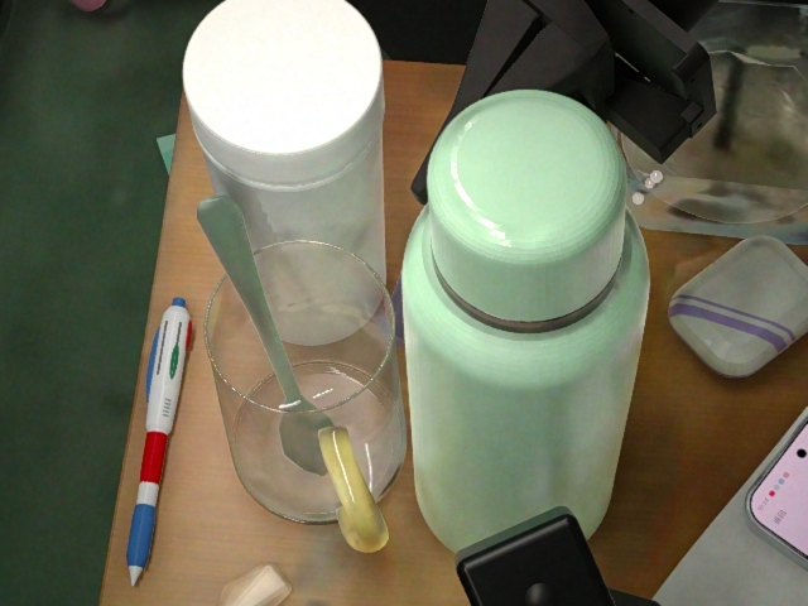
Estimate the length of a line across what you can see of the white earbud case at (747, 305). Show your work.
Real size ≈ 6.1 cm
Opposite edges: (692, 350), (803, 262)
Size in the image = sqrt((803 - 692)^2 + (350 - 262)^2) = 142 px
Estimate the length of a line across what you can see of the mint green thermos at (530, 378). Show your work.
Real size ≈ 7.9 cm
Opposite edges: (408, 377), (634, 380)
Size in the image = sqrt((634 - 408)^2 + (380 - 377)^2) = 226 px
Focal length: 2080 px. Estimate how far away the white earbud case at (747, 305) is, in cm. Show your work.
Depth = focal length * real size / size in the image = 2080 * 6.1 / 142 = 89.4 cm
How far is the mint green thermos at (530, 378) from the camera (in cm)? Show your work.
Depth = focal length * real size / size in the image = 2080 * 7.9 / 226 = 72.7 cm
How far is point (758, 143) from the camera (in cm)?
88.6
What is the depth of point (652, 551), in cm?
84.1
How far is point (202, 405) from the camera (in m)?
0.87
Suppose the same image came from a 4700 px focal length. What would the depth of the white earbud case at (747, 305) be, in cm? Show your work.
Depth = focal length * real size / size in the image = 4700 * 6.1 / 142 = 201.9 cm
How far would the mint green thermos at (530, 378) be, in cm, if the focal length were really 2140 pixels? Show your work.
Depth = focal length * real size / size in the image = 2140 * 7.9 / 226 = 74.8 cm
